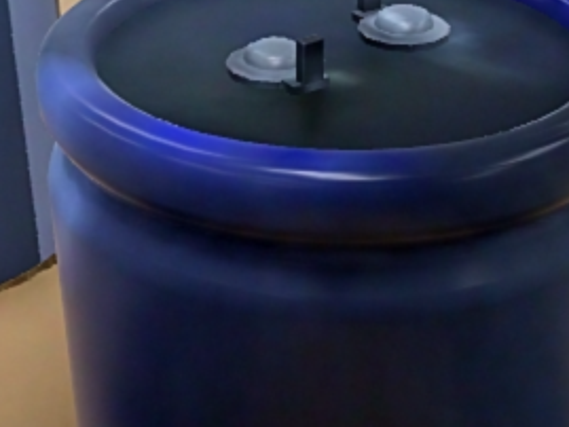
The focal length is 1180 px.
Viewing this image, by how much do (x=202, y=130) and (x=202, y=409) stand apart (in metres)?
0.016

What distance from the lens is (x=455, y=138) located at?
0.064 m

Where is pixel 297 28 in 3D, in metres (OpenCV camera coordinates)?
(0.001, -0.012, 0.078)

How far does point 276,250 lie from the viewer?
62 millimetres

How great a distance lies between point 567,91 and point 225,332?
0.081 feet

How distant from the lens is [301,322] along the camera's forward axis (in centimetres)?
6.2

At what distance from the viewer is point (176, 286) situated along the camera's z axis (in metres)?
0.064

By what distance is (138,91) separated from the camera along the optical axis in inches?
2.74

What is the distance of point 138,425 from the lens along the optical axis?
0.235 feet

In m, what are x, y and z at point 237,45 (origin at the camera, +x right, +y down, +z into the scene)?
(-0.003, -0.011, 0.076)

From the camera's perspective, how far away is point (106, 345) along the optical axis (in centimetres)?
7.1

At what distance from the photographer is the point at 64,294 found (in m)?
0.076

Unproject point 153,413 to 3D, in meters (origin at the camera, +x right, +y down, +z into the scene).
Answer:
(-0.008, 0.012, 0.070)

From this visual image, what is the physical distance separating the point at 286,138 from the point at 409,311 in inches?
0.45

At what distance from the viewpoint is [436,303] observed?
0.062m
